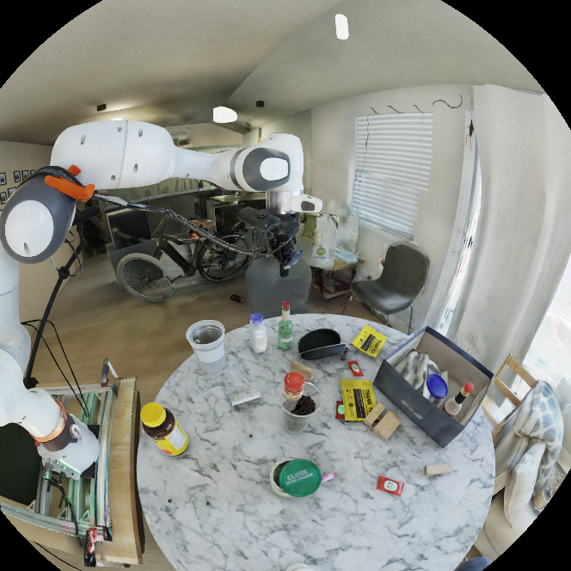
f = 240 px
[request] Find the depth of the bicycle @ (199, 248). Use inches. A rough figure will do.
[reply] Roughly 92 inches.
[request] How much distance separates the camera from the spot at (169, 237)? Use inches. A rough figure will do.
[reply] Roughly 80 inches.
[request] For this image, determine the depth of the green bottle @ (285, 338). Use inches. A rough figure will do.
[reply] Roughly 30 inches.
[request] The spot at (230, 353) vs the translucent container @ (212, 363): is the first one nearer the camera? Answer yes or no.
[reply] No.
[request] I need to know which of the spot at (373, 325) and the chair @ (399, 267) is farther from the camera.
[reply] The chair @ (399, 267).
